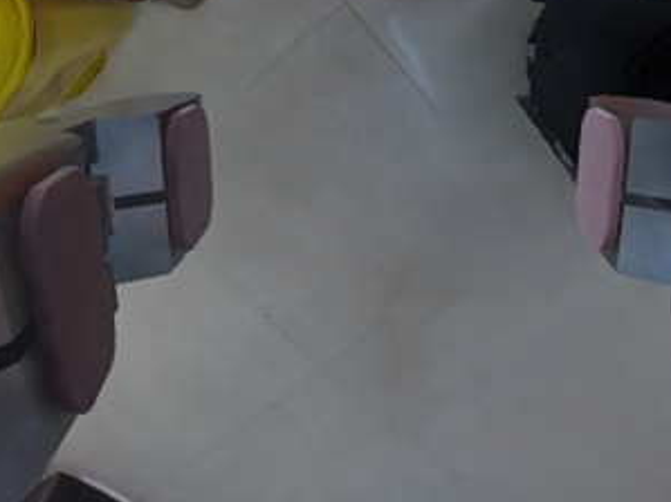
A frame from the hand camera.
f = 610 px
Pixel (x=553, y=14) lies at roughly 0.89 m from the camera.
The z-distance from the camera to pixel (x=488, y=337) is 1.43 m.
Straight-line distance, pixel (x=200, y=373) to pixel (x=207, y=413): 0.13 m.
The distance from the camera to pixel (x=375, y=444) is 1.57 m.
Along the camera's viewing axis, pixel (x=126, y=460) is 1.62 m out.
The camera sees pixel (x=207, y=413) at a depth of 1.53 m.
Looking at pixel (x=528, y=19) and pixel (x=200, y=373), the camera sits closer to pixel (x=528, y=19).
